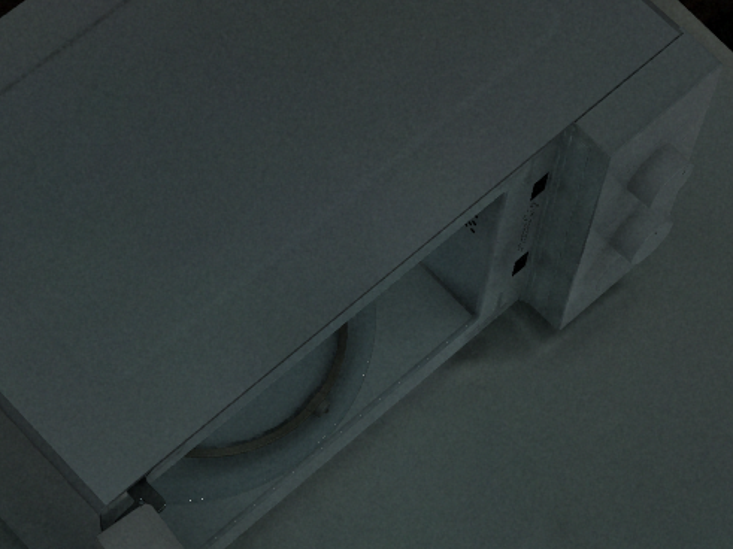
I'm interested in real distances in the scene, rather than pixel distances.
The spot at pixel column 709, row 546 lies at a distance from the spot at pixel column 39, row 178 of about 1.7 feet.
In this image, the depth of the spot at pixel column 241, row 254 is roughly 4.3 feet.
Seen from the camera, the spot at pixel column 709, row 546 lies at a depth of 5.0 feet.
The 3D distance between the spot at pixel column 241, row 254 and the spot at pixel column 699, row 99 comes to 1.0 feet.
The distance separating the spot at pixel column 208, row 129 and the spot at pixel column 427, row 330 is roughly 0.8 feet.
Between the spot at pixel column 609, row 330 and the spot at pixel column 39, row 178, the more distant from the lens is the spot at pixel column 609, row 330.
